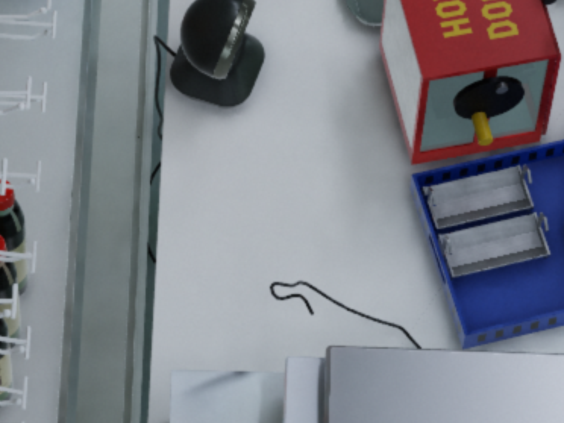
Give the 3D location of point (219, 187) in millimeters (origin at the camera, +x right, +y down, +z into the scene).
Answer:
(-70, -27, 3848)

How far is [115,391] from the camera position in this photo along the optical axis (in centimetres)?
434.1

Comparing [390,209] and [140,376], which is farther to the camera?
[140,376]

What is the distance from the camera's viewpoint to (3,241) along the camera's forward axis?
3.834 m

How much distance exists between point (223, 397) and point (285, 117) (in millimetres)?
418

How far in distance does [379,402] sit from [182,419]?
0.224 meters

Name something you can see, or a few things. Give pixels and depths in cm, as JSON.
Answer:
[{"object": "black domed gadget", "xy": [208, 64], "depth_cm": 381.0}, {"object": "warmer", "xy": [493, 31], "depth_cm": 372.7}]

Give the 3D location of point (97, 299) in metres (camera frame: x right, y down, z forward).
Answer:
(-0.233, 0.111, 4.401)

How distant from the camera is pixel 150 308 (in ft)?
15.107

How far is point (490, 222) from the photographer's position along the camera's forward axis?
3.832m

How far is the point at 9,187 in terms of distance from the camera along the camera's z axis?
3718mm

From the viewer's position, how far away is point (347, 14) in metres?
3.958

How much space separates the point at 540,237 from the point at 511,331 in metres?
0.118

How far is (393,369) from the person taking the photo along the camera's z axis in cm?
351.6

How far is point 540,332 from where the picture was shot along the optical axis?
12.388ft

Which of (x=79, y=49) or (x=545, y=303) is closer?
(x=545, y=303)

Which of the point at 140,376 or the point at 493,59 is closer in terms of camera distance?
the point at 493,59

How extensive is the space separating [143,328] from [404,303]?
0.697 metres
